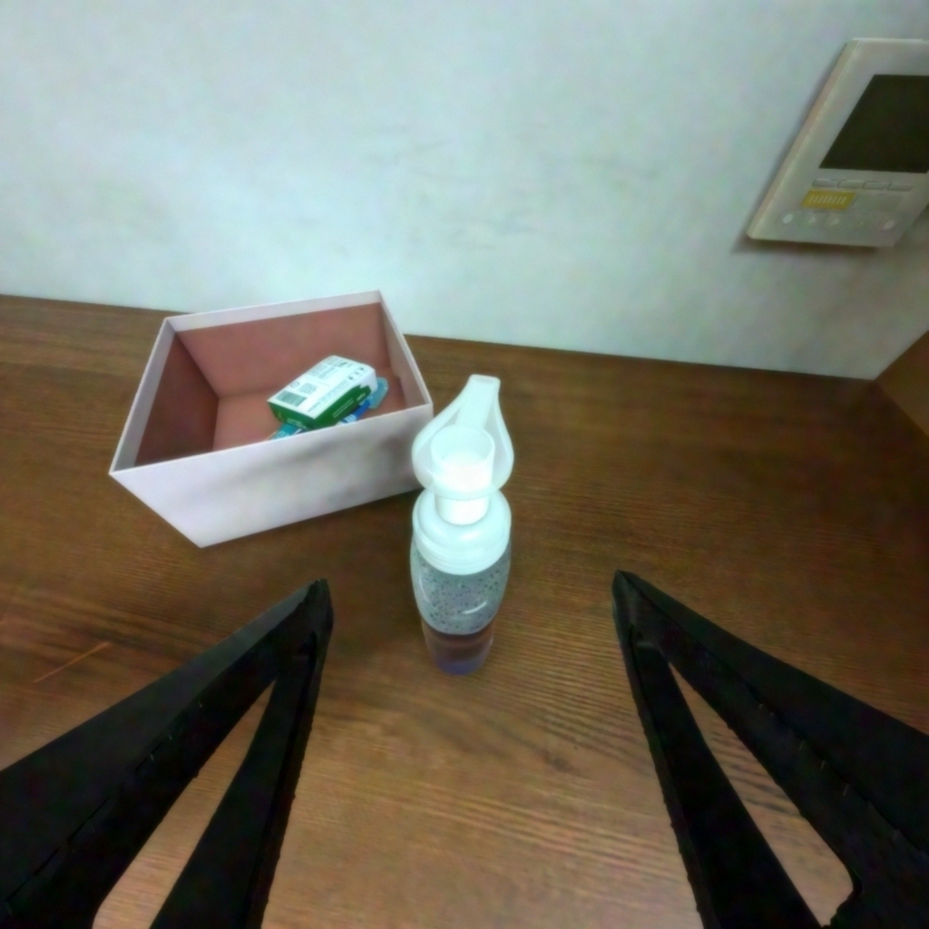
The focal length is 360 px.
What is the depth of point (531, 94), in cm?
29.8
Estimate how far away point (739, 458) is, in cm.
34.5
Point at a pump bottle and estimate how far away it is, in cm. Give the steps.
Pixel: (475, 601)
Edges: (416, 602), (500, 604)
Span in pixels = sqrt((500 - 416)**2 + (604 - 602)**2) = 84 px
Physical span ~ 3.6 cm
Depth = focal length * physical span / span in pixels = 360 * 3.6 / 84 = 15.4 cm
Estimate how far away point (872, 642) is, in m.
0.239
